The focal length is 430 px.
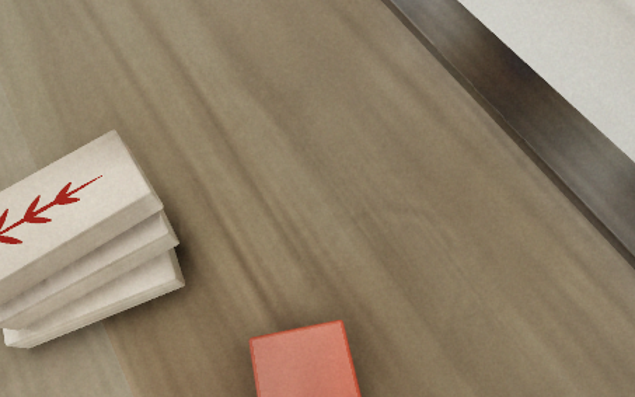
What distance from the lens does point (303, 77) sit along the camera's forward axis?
19.8 centimetres

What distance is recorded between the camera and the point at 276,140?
18.5cm

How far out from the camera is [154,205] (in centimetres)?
13.6

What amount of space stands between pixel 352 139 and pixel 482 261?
2.75 inches

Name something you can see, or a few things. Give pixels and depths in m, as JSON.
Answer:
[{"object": "white block", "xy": [83, 212], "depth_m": 0.125}, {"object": "red cube", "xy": [318, 387], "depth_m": 0.123}]

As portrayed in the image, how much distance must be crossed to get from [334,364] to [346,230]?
0.058 meters

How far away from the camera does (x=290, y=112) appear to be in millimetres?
190

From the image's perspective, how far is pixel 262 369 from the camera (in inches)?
4.88

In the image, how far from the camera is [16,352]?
0.148 m

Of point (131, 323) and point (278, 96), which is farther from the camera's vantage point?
point (278, 96)

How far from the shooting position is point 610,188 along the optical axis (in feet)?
0.576

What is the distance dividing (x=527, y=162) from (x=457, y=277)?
0.058 metres

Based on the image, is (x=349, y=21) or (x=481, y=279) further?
(x=349, y=21)

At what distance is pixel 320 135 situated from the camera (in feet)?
0.612

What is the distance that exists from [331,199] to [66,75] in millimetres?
138

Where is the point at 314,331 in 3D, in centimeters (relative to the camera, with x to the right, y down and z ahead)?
(-0.1, 4.0, 12.9)

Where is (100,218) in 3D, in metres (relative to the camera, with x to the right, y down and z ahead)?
(-0.065, 0.006, 0.124)
